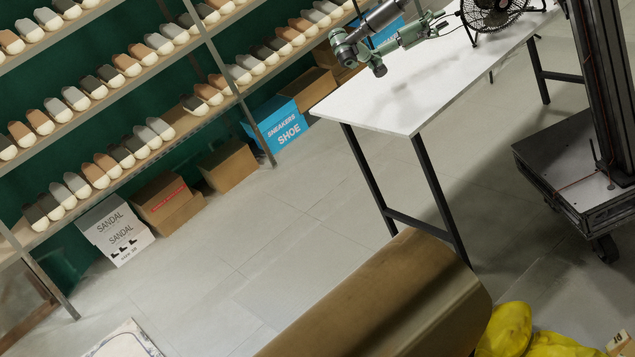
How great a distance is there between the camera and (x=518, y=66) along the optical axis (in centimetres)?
424.5

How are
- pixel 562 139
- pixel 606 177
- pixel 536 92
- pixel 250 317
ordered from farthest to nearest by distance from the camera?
pixel 536 92 > pixel 250 317 > pixel 562 139 > pixel 606 177

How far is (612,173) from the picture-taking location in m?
2.58

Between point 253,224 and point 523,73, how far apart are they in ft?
6.02

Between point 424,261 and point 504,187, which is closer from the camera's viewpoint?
point 424,261

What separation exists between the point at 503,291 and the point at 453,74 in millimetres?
910

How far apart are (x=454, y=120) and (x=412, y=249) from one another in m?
1.73

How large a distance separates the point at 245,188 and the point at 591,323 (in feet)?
7.86

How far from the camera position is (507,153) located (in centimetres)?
359.0

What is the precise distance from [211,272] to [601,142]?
2.17 metres

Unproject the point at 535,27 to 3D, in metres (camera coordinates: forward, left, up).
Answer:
(2.785, -0.870, 0.605)

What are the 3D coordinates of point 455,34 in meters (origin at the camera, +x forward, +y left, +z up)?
(3.023, -0.599, 0.625)

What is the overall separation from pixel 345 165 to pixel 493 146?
89.1cm

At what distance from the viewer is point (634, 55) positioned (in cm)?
383.4

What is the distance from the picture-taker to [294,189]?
4.15m

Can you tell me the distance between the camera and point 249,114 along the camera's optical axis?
4.25 meters

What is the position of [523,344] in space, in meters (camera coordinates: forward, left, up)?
(2.474, -0.731, -0.590)

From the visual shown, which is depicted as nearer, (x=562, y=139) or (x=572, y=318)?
(x=572, y=318)

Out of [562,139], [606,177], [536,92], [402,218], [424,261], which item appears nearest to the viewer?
[424,261]

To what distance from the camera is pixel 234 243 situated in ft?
12.96

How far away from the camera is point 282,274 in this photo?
3543 mm

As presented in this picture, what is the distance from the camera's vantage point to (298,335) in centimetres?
236.9
